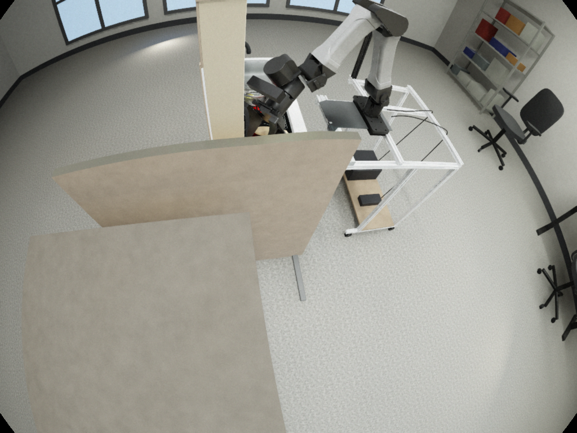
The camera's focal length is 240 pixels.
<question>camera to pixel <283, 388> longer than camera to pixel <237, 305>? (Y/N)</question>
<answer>Y.</answer>
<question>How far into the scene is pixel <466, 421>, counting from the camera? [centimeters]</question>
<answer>84.5 centimetres.</answer>
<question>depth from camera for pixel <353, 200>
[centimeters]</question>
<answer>134.4 centimetres.</answer>
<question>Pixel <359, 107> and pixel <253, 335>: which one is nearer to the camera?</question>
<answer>Pixel <253, 335>.</answer>
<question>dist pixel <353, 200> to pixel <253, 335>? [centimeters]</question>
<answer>105.6 centimetres.</answer>
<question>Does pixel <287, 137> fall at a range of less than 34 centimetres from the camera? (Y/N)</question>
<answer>N.</answer>
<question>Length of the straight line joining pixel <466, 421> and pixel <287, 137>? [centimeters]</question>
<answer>194.4 centimetres.</answer>
